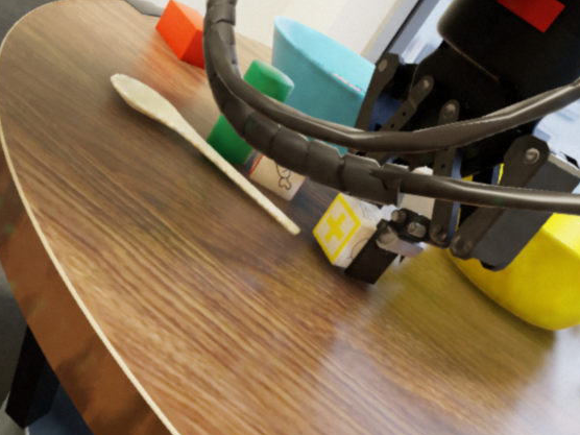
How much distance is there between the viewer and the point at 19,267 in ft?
0.812

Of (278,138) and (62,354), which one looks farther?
(62,354)

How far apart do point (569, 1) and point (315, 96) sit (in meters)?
0.211

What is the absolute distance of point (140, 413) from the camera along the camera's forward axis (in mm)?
205

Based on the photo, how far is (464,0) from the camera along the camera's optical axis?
12.13 inches

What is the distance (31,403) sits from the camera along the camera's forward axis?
71.6 centimetres

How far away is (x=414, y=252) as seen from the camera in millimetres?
348

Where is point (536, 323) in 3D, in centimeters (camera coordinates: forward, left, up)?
(47.0, -17.3, -7.5)

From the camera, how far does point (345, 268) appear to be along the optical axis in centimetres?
36.1

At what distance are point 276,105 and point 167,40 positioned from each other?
398 millimetres

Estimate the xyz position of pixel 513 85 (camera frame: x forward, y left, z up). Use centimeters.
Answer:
(30.5, -10.2, 6.1)

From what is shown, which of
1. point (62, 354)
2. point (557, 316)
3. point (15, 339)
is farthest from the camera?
point (15, 339)

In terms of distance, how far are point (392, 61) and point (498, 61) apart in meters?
0.089

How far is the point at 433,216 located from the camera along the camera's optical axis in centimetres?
31.9

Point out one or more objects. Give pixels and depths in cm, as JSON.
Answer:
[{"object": "cream spoon", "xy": [142, 94], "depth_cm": 39.8}]

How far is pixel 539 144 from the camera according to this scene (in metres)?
0.282

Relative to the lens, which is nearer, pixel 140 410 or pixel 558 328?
pixel 140 410

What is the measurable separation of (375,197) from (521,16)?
163 millimetres
